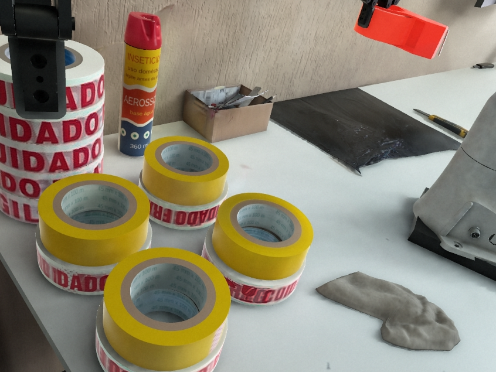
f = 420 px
Of the black sheet at (379, 128) and the red-lettered tape roll at (81, 125), the shallower in depth is the red-lettered tape roll.
The yellow tape roll at (182, 338) measures 0.122 m across.
